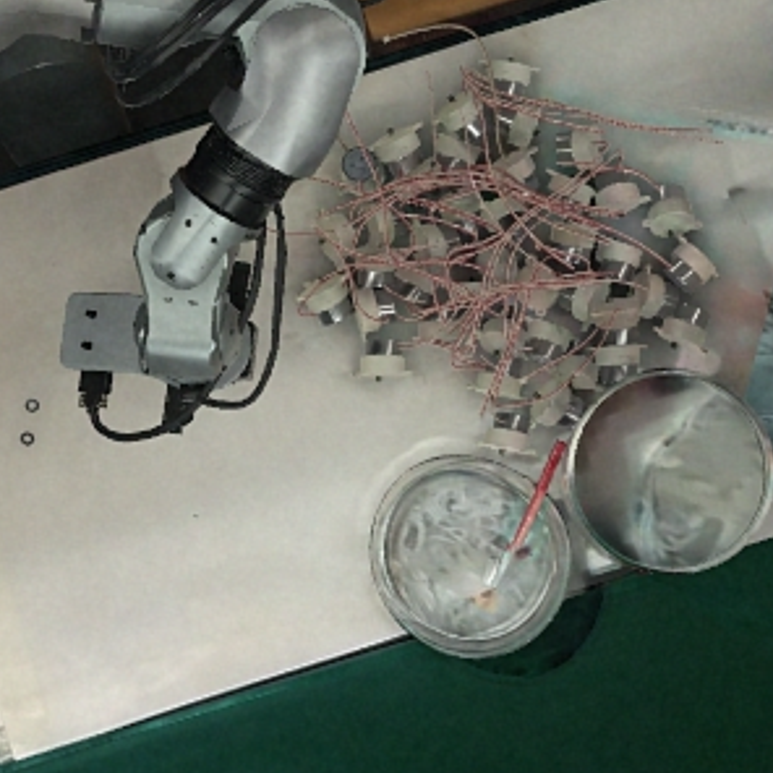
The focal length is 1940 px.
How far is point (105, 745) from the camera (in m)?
1.33
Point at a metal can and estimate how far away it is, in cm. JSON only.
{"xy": [698, 481], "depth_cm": 126.9}
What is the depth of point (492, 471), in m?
1.33
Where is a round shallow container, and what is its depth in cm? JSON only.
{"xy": [455, 604], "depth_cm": 133.1}
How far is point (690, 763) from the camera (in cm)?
133.0
